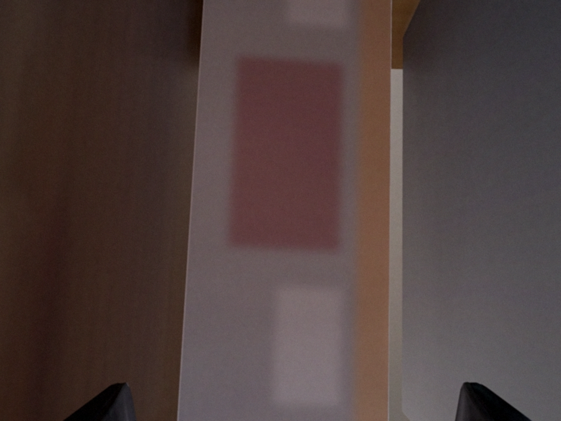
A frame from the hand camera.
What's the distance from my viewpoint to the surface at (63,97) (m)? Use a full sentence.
The distance between the lens and the surface at (63,97) is 0.114 metres.
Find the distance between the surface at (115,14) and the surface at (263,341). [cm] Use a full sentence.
A string stretched from the surface at (115,14) to the surface at (263,341) would measure 10.7 centimetres.
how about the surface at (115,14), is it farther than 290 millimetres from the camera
no
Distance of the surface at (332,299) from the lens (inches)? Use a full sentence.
From the lens, the surface at (332,299) is about 3.7 inches away.
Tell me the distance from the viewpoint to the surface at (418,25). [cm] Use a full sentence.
The surface at (418,25) sits 25.4 centimetres from the camera.
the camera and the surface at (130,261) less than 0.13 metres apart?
no
